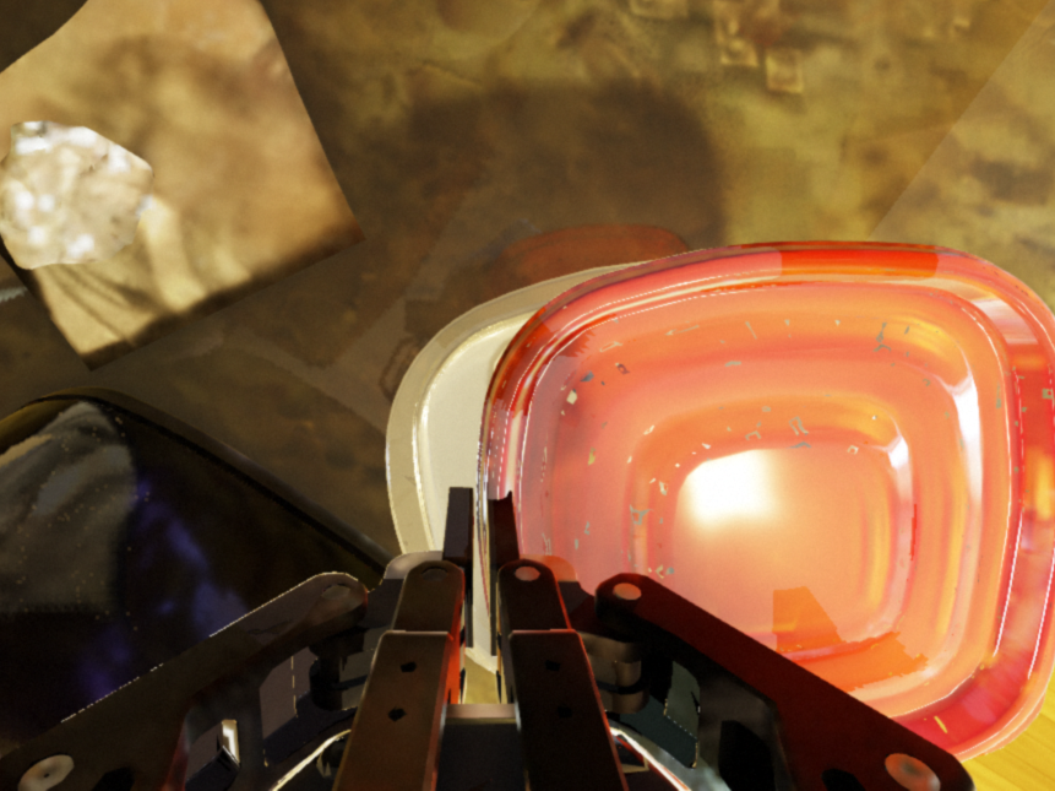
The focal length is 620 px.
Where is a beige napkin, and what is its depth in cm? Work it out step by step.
Pixel: (240, 207)
Edges: (52, 34), (263, 289)
Apparent span = √((263 − 52)² + (289 − 34)²) = 331 px
Actual span ≈ 14.1 cm
Depth = focal length × actual span / apparent span = 620 × 14.1 / 331 = 26.4 cm
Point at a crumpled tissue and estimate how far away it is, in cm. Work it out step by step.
Pixel: (55, 190)
Edges: (62, 263), (83, 126)
Apparent span = √((83 − 62)² + (263 − 126)²) = 139 px
Actual span ≈ 6.1 cm
Depth = focal length × actual span / apparent span = 620 × 6.1 / 139 = 27.2 cm
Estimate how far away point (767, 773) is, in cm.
10.1
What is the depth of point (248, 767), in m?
0.101
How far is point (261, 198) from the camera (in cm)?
28.2
